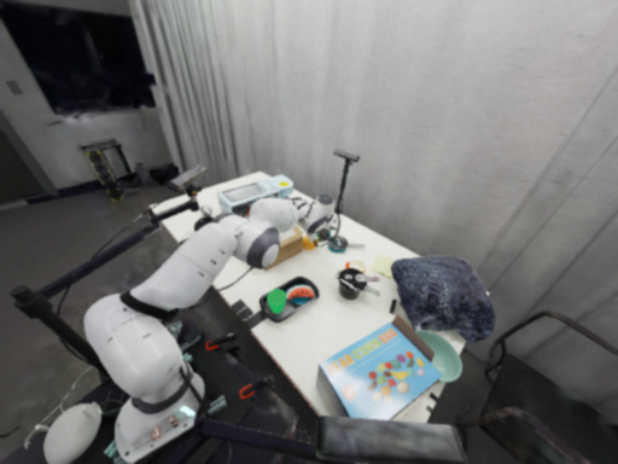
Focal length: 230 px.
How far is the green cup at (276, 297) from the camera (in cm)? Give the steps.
Physical size ≈ 9.4 cm
Edges: (276, 289), (276, 312)
Size in pixels = 312 - 289 = 23 px
Depth = focal length · physical size / size in pixels = 230 · 9.4 / 23 = 94.0 cm
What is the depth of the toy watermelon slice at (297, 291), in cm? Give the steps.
Physical size ≈ 11.4 cm
Edges: (286, 293), (312, 290)
Size in pixels = √((312 - 286)² + (293 - 290)²) = 26 px
Depth = focal length · physical size / size in pixels = 230 · 11.4 / 26 = 100.8 cm
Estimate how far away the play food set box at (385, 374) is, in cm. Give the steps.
Physical size ≈ 34.5 cm
Edges: (328, 410), (429, 347)
Size in pixels = √((429 - 328)² + (410 - 347)²) = 119 px
Depth = focal length · physical size / size in pixels = 230 · 34.5 / 119 = 66.7 cm
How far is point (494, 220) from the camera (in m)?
1.177
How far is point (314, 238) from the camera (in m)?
1.067
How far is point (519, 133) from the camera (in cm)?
98.3
